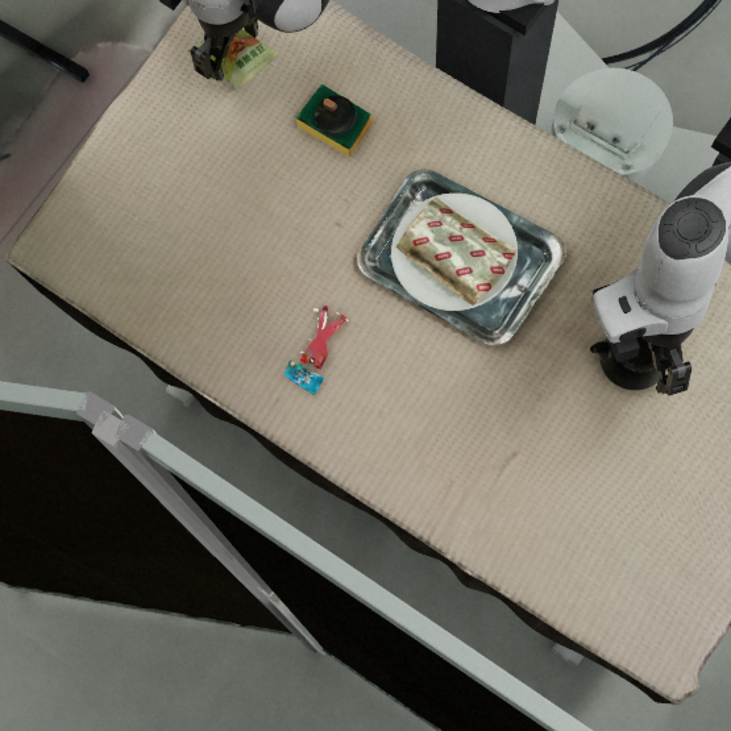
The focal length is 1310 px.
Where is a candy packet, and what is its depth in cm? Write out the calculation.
Position in the image: (328, 332)
Edges: (299, 385), (335, 308)
Apparent size = sqrt((335 - 299)^2 + (385 - 308)^2) = 85 px
Physical size: about 12.9 cm
Depth = focal length * physical size / apparent size = 1310 * 12.9 / 85 = 198.8 cm
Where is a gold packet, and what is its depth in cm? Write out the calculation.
Position in the image: (476, 270)
Edges: (412, 222), (498, 279)
Apparent size = sqrt((498 - 412)^2 + (279 - 222)^2) = 103 px
Physical size: about 15.5 cm
Depth = focal length * physical size / apparent size = 1310 * 15.5 / 103 = 197.1 cm
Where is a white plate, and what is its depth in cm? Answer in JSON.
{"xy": [440, 297], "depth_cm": 192.2}
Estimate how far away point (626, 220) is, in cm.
192.6
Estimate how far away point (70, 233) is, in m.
2.016
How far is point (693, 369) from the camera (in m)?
1.873
